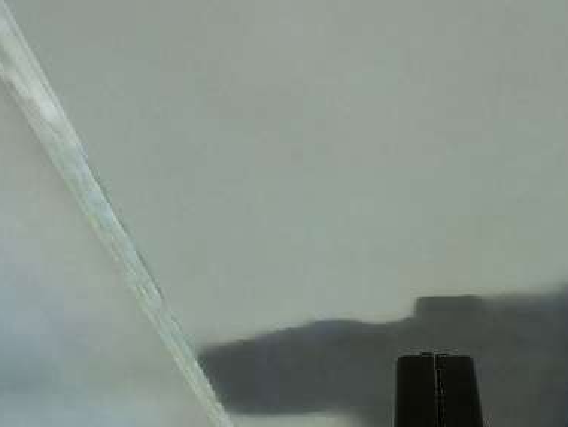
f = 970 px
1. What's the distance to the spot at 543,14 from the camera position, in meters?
Estimated at 0.124 m.
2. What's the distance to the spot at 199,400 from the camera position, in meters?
Estimated at 0.295 m.
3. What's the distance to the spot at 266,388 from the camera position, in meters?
Estimated at 0.249 m.
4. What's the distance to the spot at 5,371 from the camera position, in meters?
Estimated at 0.265 m.
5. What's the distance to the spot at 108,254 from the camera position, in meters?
Estimated at 0.208 m.
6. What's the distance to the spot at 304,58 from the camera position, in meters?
Estimated at 0.131 m.
